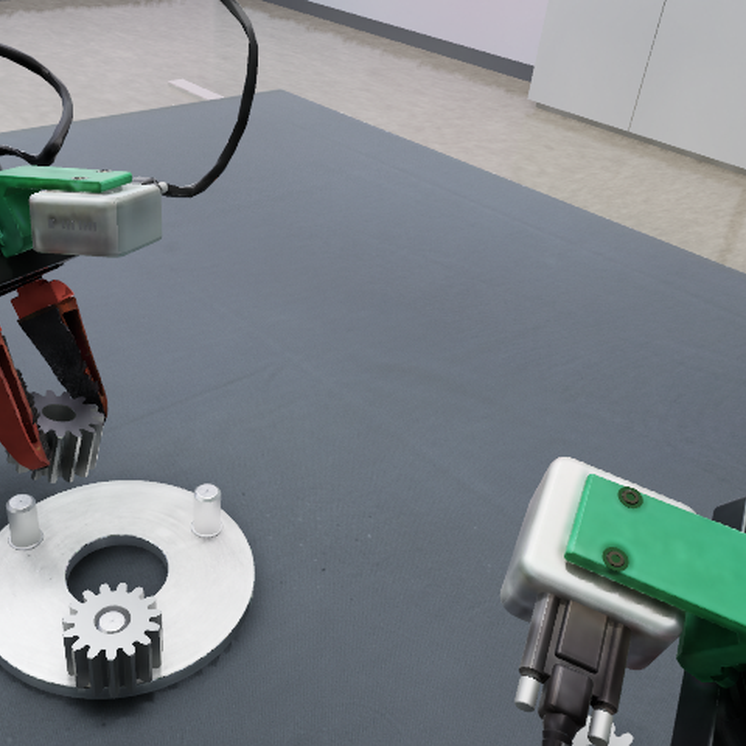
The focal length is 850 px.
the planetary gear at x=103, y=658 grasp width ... 4.2 cm
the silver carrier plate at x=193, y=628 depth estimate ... 40.0 cm
